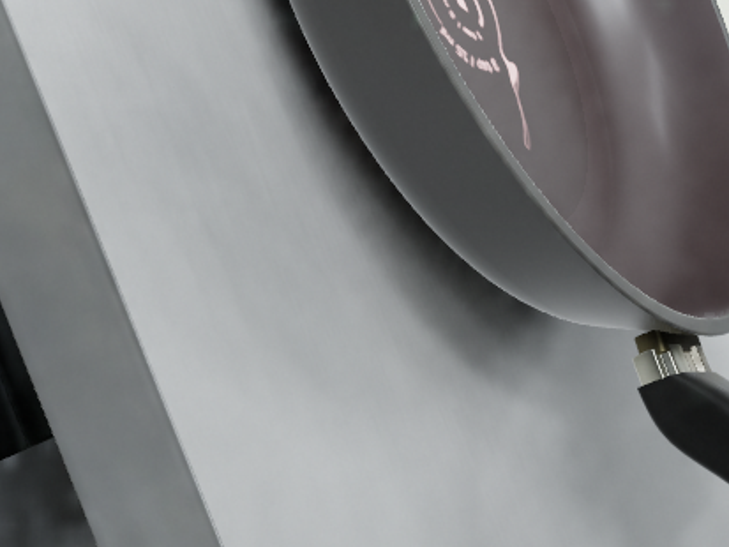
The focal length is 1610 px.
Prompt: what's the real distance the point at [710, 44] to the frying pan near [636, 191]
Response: 8.4 centimetres.

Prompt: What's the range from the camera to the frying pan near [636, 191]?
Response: 69.7 centimetres.

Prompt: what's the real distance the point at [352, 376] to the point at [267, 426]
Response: 5.2 centimetres.

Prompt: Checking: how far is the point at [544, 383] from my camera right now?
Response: 59.9 centimetres.

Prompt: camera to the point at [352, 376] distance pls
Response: 49.0 centimetres.

